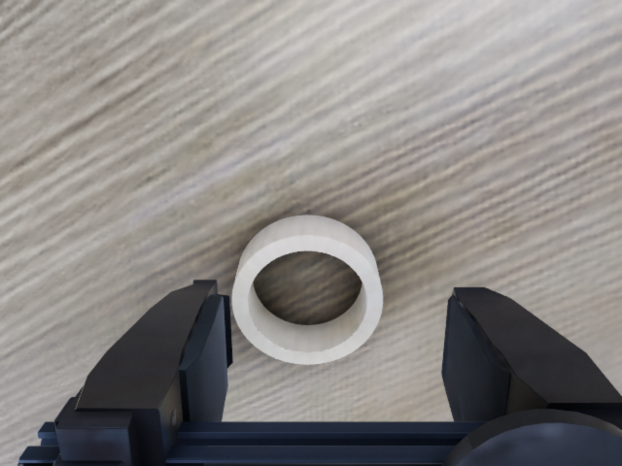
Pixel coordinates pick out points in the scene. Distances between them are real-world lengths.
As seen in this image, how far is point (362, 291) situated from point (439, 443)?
7.3cm

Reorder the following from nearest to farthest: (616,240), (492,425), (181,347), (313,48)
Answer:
(492,425) → (181,347) → (313,48) → (616,240)

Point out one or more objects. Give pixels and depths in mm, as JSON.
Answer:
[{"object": "light wooden ring", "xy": [362, 314], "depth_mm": 153}]

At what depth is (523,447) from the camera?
0.070 metres

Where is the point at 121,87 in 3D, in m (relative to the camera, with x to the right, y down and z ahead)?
(-0.048, -0.037, 0.140)

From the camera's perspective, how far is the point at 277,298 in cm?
16.6

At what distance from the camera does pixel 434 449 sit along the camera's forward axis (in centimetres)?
8.4

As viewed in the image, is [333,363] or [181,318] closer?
[181,318]

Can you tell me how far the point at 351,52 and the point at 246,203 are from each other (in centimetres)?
4.9

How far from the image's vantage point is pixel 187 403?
0.090m

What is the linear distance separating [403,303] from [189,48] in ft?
0.311

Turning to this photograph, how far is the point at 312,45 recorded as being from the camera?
13.5 cm

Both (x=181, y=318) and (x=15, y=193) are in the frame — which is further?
(x=15, y=193)

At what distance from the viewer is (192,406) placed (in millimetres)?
92

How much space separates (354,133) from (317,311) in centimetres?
5.6

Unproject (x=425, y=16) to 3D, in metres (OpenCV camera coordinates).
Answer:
(0.028, -0.053, 0.133)

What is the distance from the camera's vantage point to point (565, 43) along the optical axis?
0.444ft

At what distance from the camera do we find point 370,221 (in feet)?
0.510
